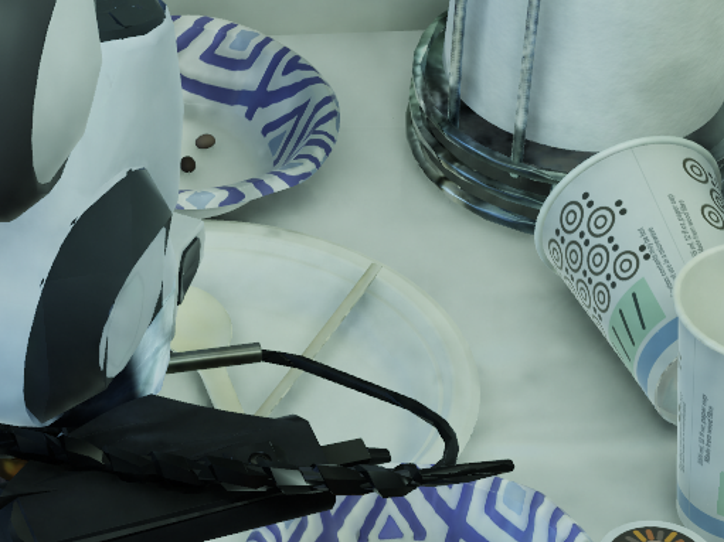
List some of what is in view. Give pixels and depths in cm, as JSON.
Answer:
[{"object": "paper towel holder", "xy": [430, 87], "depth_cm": 288.1}]

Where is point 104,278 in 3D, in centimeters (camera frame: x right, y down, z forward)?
(-9.5, 0.3, 226.9)

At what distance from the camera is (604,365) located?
2.775 metres

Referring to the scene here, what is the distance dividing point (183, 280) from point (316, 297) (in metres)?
0.326

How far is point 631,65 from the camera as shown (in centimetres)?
280.3

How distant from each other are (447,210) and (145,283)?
22.35 inches

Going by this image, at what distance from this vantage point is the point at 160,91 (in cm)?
232.6

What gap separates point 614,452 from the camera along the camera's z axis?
2.726 meters

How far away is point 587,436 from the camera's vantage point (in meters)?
2.733

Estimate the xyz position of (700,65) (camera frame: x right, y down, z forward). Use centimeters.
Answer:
(15.5, -9.4, 282.4)

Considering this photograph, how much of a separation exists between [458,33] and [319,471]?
1.619 ft

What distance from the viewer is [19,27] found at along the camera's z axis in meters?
1.866

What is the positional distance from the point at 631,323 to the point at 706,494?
10.2 centimetres

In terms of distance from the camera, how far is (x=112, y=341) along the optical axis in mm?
2286

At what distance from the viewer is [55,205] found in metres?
2.270
